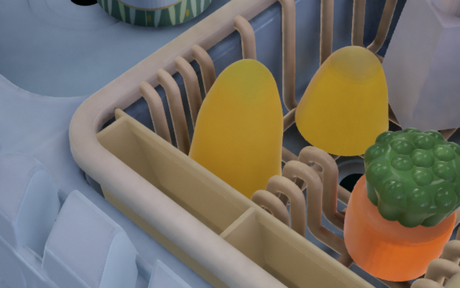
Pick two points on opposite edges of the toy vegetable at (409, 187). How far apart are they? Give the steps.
Physical size ≈ 5.0 cm
Edge pixels: (380, 277), (429, 130)
Apparent size = √((429 - 380)² + (277 - 130)²) = 155 px
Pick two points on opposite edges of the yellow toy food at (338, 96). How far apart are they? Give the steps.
Physical size ≈ 3.7 cm
Edge pixels: (310, 81), (388, 123)
Apparent size = √((388 - 310)² + (123 - 81)²) = 89 px
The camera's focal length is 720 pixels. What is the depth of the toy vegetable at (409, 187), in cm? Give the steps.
Depth = focal length · physical size / apparent size = 720 · 5.0 / 155 = 23.2 cm
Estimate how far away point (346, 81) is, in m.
0.271
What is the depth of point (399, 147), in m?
0.214
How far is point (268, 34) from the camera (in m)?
0.280
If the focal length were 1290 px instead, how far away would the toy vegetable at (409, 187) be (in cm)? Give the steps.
Depth = focal length · physical size / apparent size = 1290 · 5.0 / 155 = 41.6 cm
